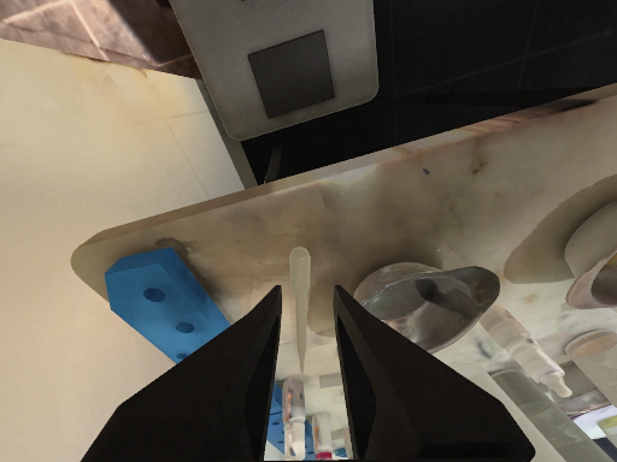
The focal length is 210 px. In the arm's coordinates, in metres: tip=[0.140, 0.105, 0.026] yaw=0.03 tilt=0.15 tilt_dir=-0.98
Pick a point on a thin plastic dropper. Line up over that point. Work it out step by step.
Thin plastic dropper: at (298, 262)
Going straight down, the gripper lands at: (305, 271)
Offset right in the image: about -0.005 m
Offset up in the image: about 0.008 m
Image right, in the arm's axes = (cos(yaw), sin(yaw)) = (cos(0.03), sin(0.03)) = (1.000, 0.030)
Image up, in the arm's axes = (-sin(yaw), cos(yaw)) = (-0.030, 1.000)
Move = offset right * image right + offset up * image up = -0.005 * (1.000, 0.030) + 0.008 * (-0.030, 1.000) = (-0.005, 0.008) m
Target = tip + move = (0.140, 0.105) + (-0.005, 0.008) = (0.135, 0.113) m
Length of the move = sqrt((-0.005)^2 + 0.008^2) = 0.009 m
Lined up already (within 0.02 m)? 0.009 < 0.02, so yes
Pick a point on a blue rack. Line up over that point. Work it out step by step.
Blue rack: at (156, 297)
Going straight down, the gripper lands at: (305, 271)
Offset right in the image: about -0.090 m
Offset up in the image: about -0.014 m
Image right, in the arm's axes = (cos(yaw), sin(yaw)) = (cos(0.03), sin(0.03)) = (1.000, 0.030)
Image up, in the arm's axes = (-sin(yaw), cos(yaw)) = (-0.030, 1.000)
Move = offset right * image right + offset up * image up = -0.090 * (1.000, 0.030) + (-0.014) * (-0.030, 1.000) = (-0.090, -0.017) m
Target = tip + move = (0.140, 0.105) + (-0.090, -0.017) = (0.050, 0.088) m
Length of the move = sqrt((-0.090)^2 + (-0.017)^2) = 0.092 m
Lined up already (within 0.02 m)? 0.092 >= 0.02, so no
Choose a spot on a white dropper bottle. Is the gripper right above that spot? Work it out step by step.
White dropper bottle: at (325, 444)
Going straight down, the gripper lands at: (305, 271)
Offset right in the image: about 0.024 m
Offset up in the image: about -0.256 m
Image right, in the arm's axes = (cos(yaw), sin(yaw)) = (cos(0.03), sin(0.03)) = (1.000, 0.030)
Image up, in the arm's axes = (-sin(yaw), cos(yaw)) = (-0.030, 1.000)
Move = offset right * image right + offset up * image up = 0.024 * (1.000, 0.030) + (-0.256) * (-0.030, 1.000) = (0.032, -0.255) m
Target = tip + move = (0.140, 0.105) + (0.032, -0.255) = (0.172, -0.150) m
Length of the move = sqrt(0.032^2 + (-0.255)^2) = 0.257 m
Lined up (within 0.02 m)? 0.257 >= 0.02, so no
